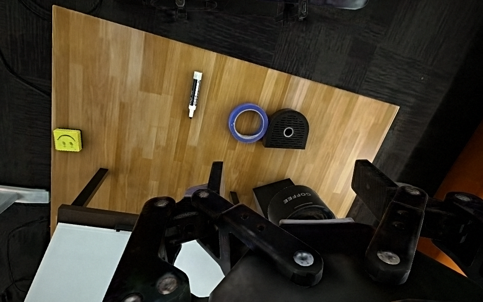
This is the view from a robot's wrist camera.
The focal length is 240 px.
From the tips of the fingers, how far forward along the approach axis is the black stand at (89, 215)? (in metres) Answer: The black stand at (89, 215): 0.219 metres.
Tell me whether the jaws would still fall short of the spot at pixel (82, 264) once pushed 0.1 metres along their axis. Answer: Yes
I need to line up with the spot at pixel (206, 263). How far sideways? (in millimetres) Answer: Around 103 millimetres to the left.
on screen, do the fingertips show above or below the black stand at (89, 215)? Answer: The fingertips appear above the black stand at (89, 215) in the picture.
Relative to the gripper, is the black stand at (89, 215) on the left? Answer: Yes
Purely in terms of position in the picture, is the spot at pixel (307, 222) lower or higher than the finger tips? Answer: In the picture, the spot at pixel (307, 222) appears lower than the finger tips.
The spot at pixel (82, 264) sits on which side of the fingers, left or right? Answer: Left for the spot at pixel (82, 264).
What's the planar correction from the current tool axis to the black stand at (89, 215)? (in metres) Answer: It's 0.320 metres to the left and 0.210 metres down.
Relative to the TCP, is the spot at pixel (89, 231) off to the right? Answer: No
